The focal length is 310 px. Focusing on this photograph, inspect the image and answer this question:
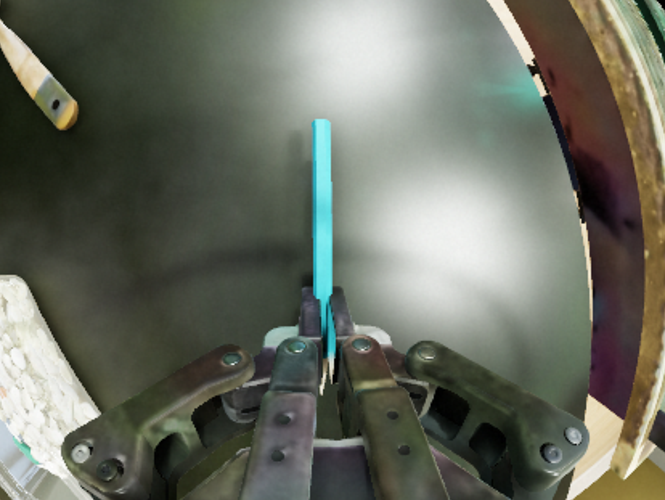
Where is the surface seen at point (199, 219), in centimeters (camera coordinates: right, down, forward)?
(-6.4, -1.6, 13.9)

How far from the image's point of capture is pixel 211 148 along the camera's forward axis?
136 mm

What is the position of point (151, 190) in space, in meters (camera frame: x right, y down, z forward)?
(-0.091, -0.032, 0.135)

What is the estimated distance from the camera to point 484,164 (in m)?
0.148

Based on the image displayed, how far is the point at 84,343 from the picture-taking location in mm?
139

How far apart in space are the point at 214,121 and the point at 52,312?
0.524 ft

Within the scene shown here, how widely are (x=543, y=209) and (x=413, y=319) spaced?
0.344 ft

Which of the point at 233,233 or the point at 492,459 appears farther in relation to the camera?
the point at 233,233

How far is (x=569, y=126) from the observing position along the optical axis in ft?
0.612

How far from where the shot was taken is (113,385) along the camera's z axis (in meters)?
0.143

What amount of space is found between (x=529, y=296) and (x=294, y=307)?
0.458 ft

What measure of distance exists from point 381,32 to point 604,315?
0.286 meters

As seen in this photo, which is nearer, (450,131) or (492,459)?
(492,459)

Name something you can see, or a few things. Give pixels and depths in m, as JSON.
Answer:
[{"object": "blue pencil", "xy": [322, 288], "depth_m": 0.115}, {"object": "clear plastic box", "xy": [7, 315], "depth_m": 0.099}]

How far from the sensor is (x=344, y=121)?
0.460 ft

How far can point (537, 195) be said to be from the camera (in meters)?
0.153

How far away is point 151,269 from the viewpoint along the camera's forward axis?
13.9cm

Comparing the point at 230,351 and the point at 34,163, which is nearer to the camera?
the point at 230,351
